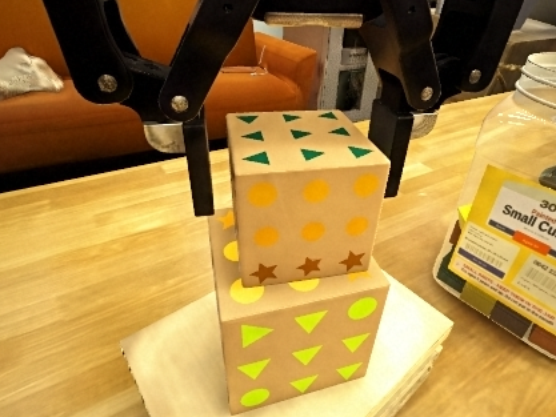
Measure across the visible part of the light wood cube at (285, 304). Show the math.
Actual size ≈ 6.9 cm
Endpoints: (217, 313), (387, 292)
Size in the image = √((387 − 217)² + (313 − 292)²) = 171 px
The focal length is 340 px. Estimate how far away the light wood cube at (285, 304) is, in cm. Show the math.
Distance from the camera = focal length × actual size ÷ size in the image = 340 × 6.9 ÷ 171 = 13.7 cm
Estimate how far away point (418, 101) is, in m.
0.119
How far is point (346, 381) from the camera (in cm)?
17.2
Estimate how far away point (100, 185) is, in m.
0.424
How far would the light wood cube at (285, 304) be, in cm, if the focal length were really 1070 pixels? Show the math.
Distance from the camera = focal length × actual size ÷ size in the image = 1070 × 6.9 ÷ 171 = 43.2 cm
